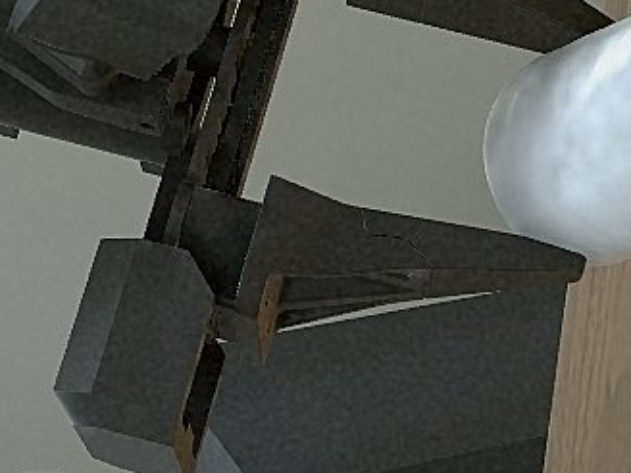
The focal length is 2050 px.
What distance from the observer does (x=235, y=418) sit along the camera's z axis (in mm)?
1019

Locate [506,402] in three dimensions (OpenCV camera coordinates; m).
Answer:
(0.098, 0.085, 1.045)

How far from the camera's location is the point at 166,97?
16.94 inches

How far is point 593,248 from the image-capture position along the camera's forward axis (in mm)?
441

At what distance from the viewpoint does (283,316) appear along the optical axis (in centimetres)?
47.3

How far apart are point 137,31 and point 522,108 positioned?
0.091 m

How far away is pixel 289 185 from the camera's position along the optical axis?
0.428m

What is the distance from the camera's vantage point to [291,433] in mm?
1009

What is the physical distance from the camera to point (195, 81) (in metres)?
0.486

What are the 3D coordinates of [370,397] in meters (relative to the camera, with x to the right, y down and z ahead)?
(0.028, 0.081, 1.043)

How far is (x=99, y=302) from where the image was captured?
0.423 metres

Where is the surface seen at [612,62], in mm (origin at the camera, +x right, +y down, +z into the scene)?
(60, -35, 409)

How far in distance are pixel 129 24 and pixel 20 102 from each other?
0.219ft

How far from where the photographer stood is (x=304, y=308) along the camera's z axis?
472 millimetres
